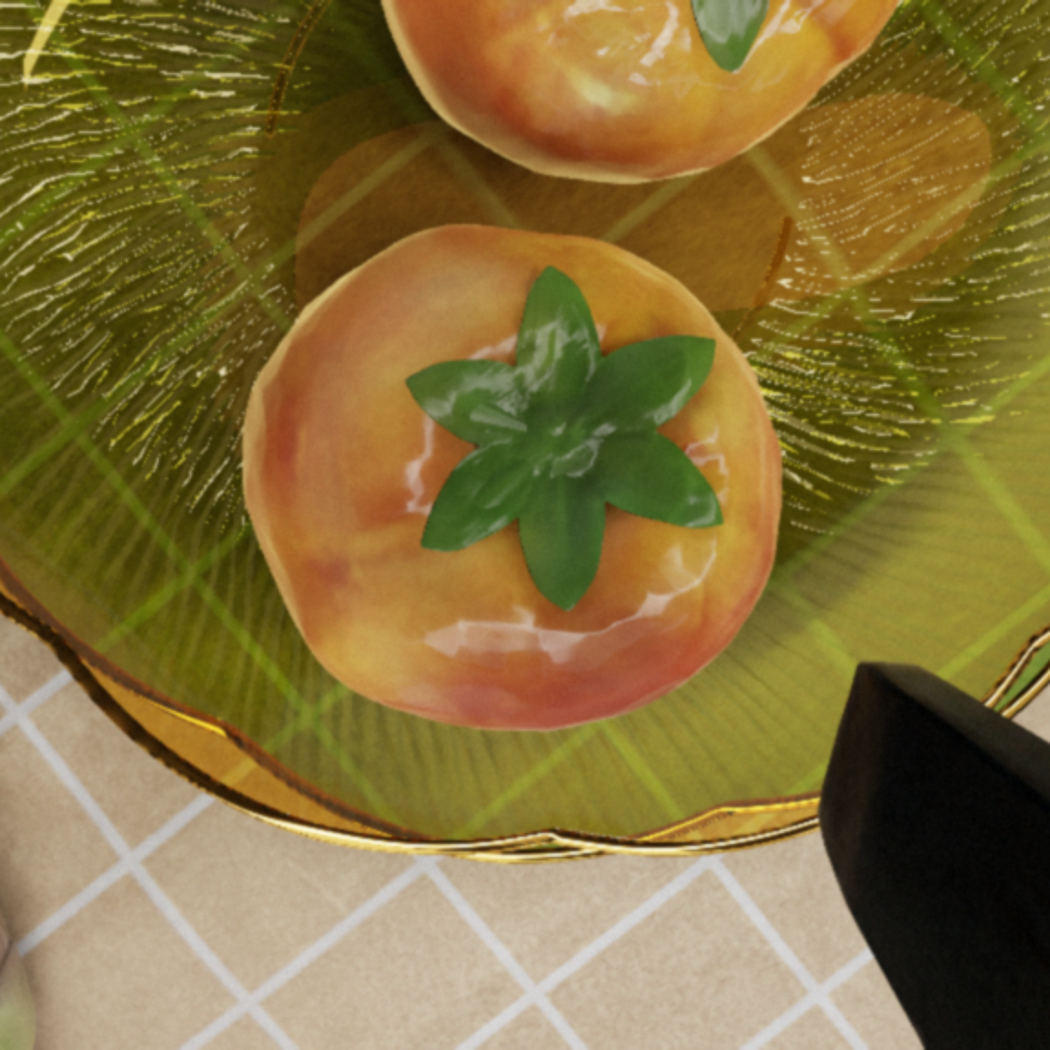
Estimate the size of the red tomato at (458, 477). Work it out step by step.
Actual size: about 7.8 cm
Endpoints: (242, 477), (782, 477)
Size in pixels = 782 - 242 = 540 px
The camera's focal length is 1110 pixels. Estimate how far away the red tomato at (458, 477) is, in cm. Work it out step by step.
Depth = focal length * actual size / size in pixels = 1110 * 7.8 / 540 = 16.0 cm
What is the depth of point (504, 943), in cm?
23.6
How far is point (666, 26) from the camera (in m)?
0.156
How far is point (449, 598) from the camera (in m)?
0.150
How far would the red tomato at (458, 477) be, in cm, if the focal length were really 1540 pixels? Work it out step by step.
Depth = focal length * actual size / size in pixels = 1540 * 7.8 / 540 = 22.2 cm
